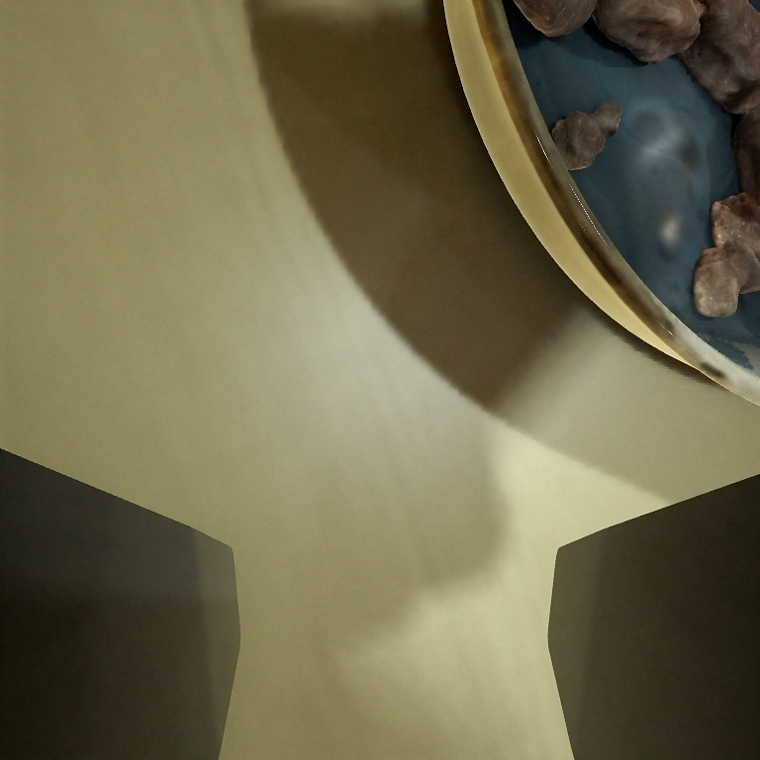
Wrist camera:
**What is the fingertip distance to point (245,680)?**
0.07 m from the fingertips.

**In the direction the gripper is pointing, how far off is point (494,70)?**
Point (494,70) is 0.09 m ahead.

**remaining fingertip advance to point (520,399)?**
Close to 0.10 m.

**To center the gripper on point (494,70), go left or right?**
Right for point (494,70).

**In the wrist image, what vertical offset does point (494,70) have from the end effector's pointing axis?**
Should be 0.03 m up.

